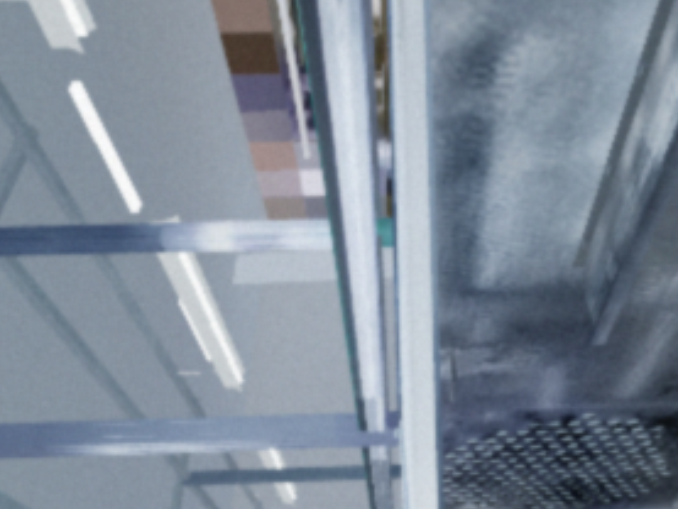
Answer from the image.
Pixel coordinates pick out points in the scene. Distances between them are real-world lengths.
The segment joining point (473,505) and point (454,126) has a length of seventeen centimetres.
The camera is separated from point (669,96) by eight centimetres.
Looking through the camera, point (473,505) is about twenty-two centimetres away.
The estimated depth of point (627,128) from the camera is ten centimetres.
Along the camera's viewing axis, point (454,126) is ten centimetres out.
